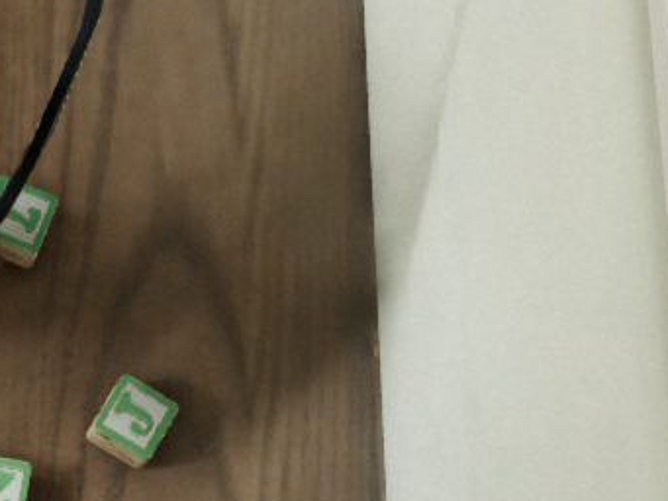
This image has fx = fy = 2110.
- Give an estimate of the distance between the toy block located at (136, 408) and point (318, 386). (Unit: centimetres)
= 9.9
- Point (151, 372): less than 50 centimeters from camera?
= no
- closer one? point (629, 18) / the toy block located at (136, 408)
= point (629, 18)
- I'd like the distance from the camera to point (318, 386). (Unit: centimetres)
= 101.8
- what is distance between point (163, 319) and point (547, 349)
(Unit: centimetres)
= 26.9
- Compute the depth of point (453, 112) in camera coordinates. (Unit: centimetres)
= 91.6
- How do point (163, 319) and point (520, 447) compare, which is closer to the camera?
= point (520, 447)
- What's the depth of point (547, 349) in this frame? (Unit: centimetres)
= 79.3
